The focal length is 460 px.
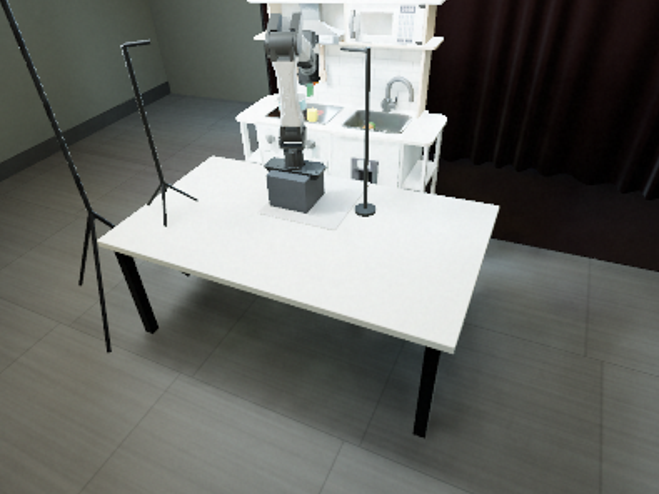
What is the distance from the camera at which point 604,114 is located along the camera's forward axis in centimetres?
223.4

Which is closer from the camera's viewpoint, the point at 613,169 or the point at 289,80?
the point at 289,80

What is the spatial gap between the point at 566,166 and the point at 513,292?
3.405ft

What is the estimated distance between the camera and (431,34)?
1.66m

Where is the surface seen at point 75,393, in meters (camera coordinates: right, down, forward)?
(-0.848, 0.487, 1.479)

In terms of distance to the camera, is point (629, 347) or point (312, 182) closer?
point (312, 182)

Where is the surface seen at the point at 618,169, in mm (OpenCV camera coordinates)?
(1394, -375, 2372)

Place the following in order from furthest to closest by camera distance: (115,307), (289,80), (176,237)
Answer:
(115,307) → (176,237) → (289,80)

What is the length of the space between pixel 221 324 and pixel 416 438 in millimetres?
802

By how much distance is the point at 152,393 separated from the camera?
4.839 ft

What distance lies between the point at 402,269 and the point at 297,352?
0.54m

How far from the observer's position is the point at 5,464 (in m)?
1.28

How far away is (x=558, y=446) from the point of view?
1.32 metres

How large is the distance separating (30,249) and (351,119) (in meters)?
1.64

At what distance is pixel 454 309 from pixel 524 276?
0.88 meters

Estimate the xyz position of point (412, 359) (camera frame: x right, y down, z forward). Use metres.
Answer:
(0.275, 0.379, 1.568)

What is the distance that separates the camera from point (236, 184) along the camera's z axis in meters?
1.70

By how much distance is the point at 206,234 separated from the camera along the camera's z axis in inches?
56.75

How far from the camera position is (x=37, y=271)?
6.592 ft

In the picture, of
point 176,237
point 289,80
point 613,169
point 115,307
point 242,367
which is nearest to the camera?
point 289,80

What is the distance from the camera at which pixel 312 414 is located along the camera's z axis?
1404 mm

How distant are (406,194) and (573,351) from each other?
0.76 metres

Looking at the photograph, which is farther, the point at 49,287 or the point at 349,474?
the point at 49,287
